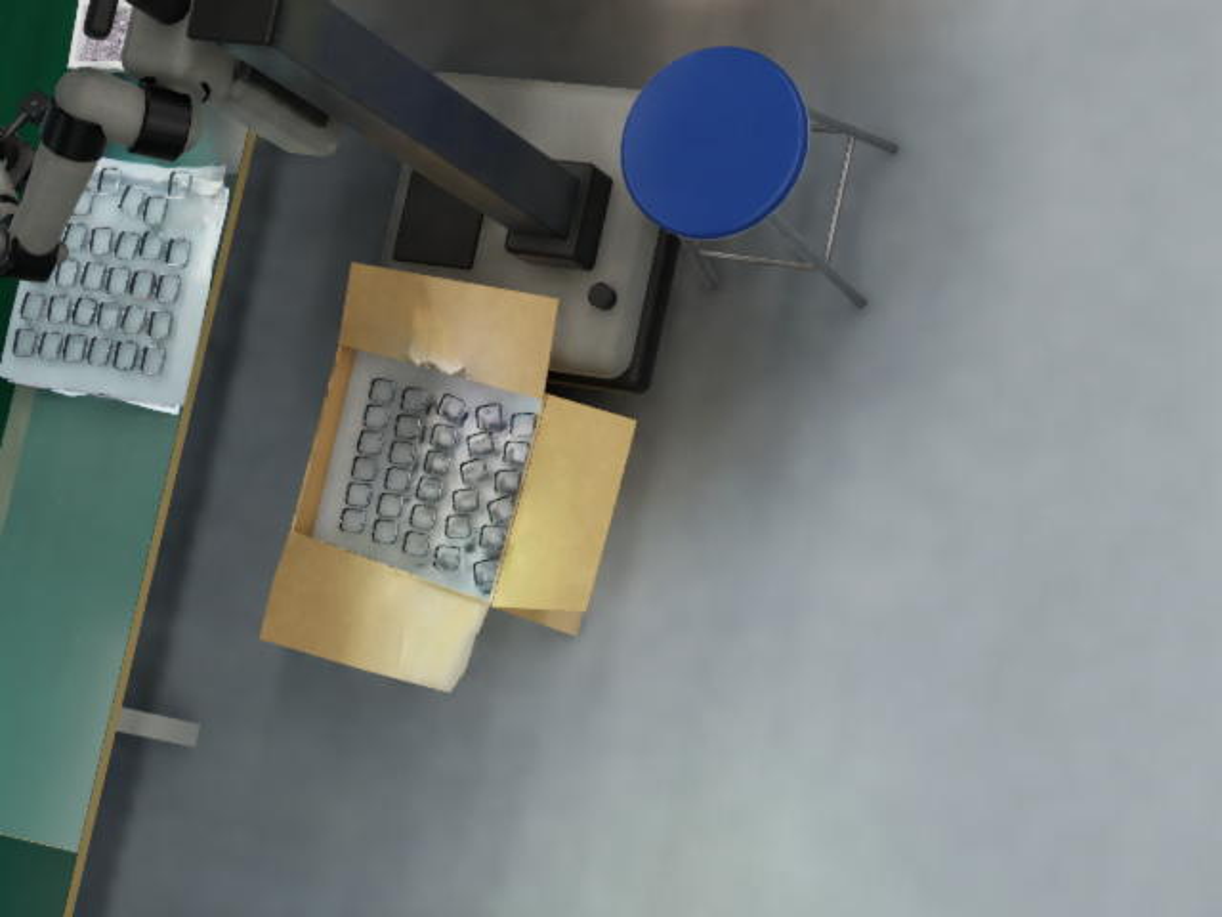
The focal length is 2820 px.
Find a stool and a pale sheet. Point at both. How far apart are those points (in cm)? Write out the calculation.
Stool: pixel (686, 123), depth ≈ 425.3 cm
Pale sheet: pixel (209, 216), depth ≈ 421.2 cm
Offset across the image ≈ 72.9 cm
Depth offset = 425.3 − 421.2 = 4.1 cm
Distance = √(offset across the image² + depth offset²) = √(72.9² + 4.1²) = 73.0 cm
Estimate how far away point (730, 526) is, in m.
4.55
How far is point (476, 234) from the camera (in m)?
4.60
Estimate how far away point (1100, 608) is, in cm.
428.2
